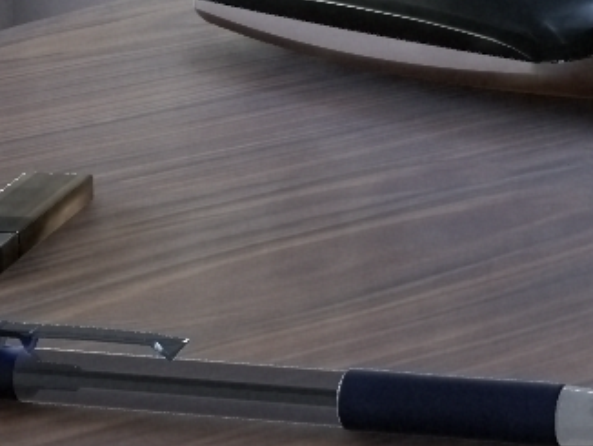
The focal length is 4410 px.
### Pixel [484, 24] or the pen @ [313, 401], farther from camera?
pixel [484, 24]

### Is pixel [513, 290] at less than 440 millimeters from the camera?
No

### Pixel [524, 164] is less than 400 millimeters from camera, true?
No

### What distance separates pixel [82, 412] from the camera? I need it in millimetres. Leave out the unit.
799

### distance from camera to pixel [102, 292]? I need it in millimetres. Leave out the unit.
889

### Between the pen @ [313, 401] and pixel [82, 412], what's the distance? I need it in millimetres. Leave out the unit.
47

### What's the depth to pixel [273, 323]? I need it in millimetres. Leave out the unit.
861

